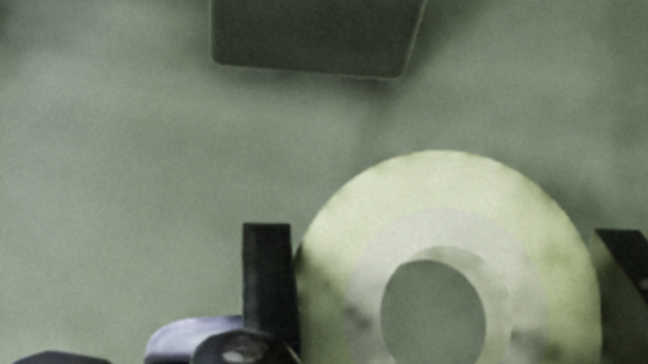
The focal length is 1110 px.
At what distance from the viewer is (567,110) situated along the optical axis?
9.49 inches

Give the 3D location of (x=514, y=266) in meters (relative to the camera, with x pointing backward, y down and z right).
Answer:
(-0.164, 0.012, 0.028)

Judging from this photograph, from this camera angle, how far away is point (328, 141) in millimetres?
235

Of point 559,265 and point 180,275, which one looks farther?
point 180,275

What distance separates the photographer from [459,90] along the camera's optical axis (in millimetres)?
241

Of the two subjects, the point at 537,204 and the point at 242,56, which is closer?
the point at 537,204

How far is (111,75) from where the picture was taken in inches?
9.28

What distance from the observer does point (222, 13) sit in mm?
215

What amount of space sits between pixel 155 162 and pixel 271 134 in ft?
0.082

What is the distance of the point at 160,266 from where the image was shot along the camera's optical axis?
22.3 cm

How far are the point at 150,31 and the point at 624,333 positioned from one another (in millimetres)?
127

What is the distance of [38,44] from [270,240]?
10.1 cm

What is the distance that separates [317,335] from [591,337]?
1.56 inches

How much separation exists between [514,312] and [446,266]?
65 mm

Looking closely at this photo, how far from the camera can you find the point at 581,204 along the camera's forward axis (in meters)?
0.234

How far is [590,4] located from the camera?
0.819ft

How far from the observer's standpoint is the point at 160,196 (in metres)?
0.228

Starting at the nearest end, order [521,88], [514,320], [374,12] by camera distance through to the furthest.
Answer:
[514,320] → [374,12] → [521,88]

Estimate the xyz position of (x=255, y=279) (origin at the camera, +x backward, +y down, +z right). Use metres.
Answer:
(-0.147, 0.013, -0.009)

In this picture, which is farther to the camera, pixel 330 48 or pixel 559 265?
pixel 330 48

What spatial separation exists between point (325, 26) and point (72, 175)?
6.1 centimetres

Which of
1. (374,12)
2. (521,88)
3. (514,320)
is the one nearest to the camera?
(514,320)

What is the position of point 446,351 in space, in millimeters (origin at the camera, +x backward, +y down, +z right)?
(-222, 34, 24)
